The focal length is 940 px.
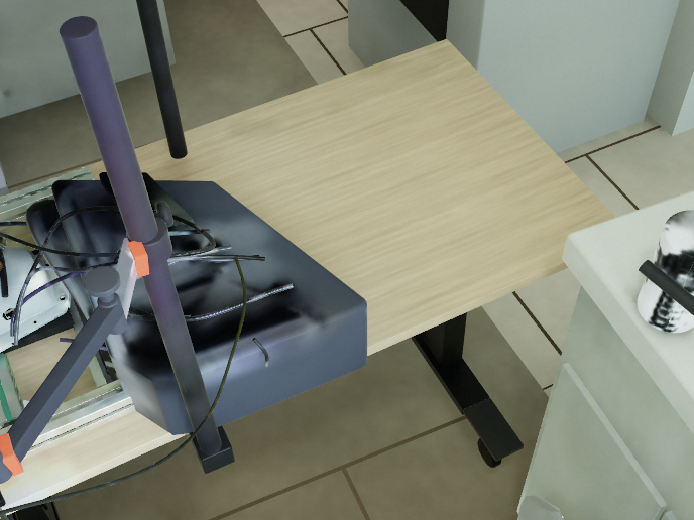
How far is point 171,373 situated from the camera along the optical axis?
1256 millimetres

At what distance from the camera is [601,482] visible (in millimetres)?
1531

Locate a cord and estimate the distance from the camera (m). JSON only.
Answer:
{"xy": [34, 271], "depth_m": 1.286}

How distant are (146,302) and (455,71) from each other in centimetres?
84.9

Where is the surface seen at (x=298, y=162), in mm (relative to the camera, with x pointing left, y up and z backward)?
(90, 178, -1713)

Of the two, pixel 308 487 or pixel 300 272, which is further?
pixel 308 487

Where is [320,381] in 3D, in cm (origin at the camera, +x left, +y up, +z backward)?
(4.0, -18.3, -140.7)

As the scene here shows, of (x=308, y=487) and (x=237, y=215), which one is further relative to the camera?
(x=308, y=487)

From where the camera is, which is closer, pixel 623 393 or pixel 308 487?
pixel 623 393

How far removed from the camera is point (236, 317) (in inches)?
51.69

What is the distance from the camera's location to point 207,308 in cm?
132.5

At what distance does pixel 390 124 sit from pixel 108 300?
0.979 meters

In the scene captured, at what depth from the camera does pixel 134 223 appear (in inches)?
37.55

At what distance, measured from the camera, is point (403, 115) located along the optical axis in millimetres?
1785

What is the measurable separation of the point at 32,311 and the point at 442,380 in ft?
3.294

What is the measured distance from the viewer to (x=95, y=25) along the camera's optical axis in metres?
0.786

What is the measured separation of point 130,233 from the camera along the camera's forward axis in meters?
0.969

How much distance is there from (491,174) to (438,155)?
10.6 centimetres
